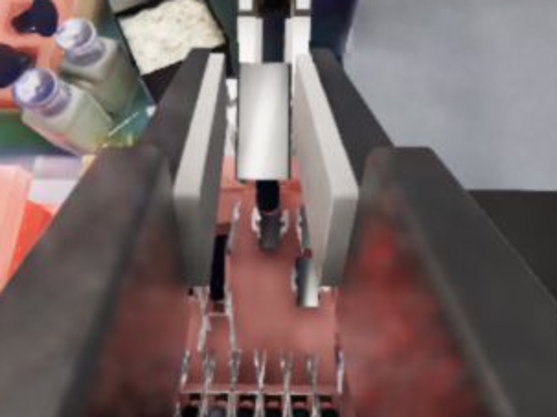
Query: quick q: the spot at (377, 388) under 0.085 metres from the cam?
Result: yes
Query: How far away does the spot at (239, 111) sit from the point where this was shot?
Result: approx. 0.101 metres
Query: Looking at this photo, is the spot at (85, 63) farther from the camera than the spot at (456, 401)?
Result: yes
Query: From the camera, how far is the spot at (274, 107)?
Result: approx. 0.101 metres
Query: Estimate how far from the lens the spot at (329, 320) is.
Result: approx. 0.281 metres
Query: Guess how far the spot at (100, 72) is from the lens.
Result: approx. 0.353 metres
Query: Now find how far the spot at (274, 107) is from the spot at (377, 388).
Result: approx. 0.077 metres
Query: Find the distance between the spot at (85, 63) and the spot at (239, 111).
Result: approx. 0.329 metres
